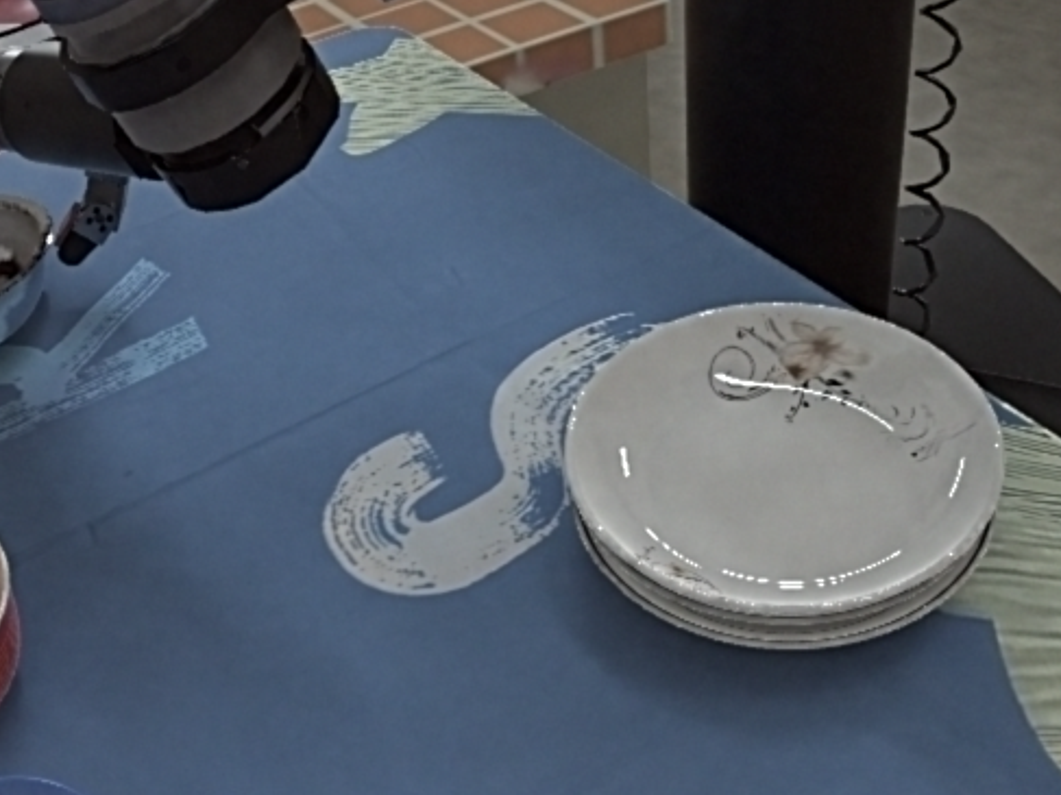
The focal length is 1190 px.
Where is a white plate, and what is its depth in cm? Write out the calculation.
Location: (767, 467)
Edges: (564, 458), (1003, 458)
Span in the image = 1003 - 564 = 439 px
Physical span ≈ 17.2 cm
Depth = focal length * physical span / span in the image = 1190 * 17.2 / 439 = 46.6 cm
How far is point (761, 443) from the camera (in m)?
0.494
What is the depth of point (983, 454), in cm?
45.7
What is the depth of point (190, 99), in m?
0.341
